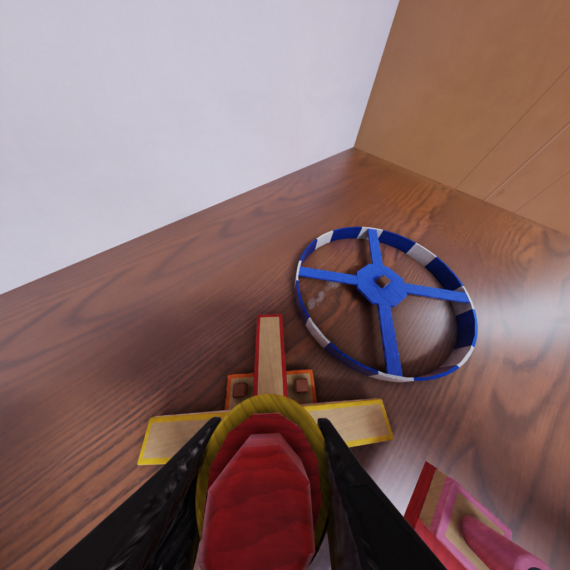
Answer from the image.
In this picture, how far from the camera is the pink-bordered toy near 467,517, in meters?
About 0.099 m from the camera.
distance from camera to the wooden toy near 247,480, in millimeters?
Roughly 42 mm from the viewpoint.
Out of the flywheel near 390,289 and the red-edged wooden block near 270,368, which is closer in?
the red-edged wooden block
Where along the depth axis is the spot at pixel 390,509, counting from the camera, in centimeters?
It's roughly 4.7 cm from the lens.
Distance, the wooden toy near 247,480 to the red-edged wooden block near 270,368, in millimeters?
Best guess: 134 mm.
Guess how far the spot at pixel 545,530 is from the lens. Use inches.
It's roughly 5.9 in from the lens.
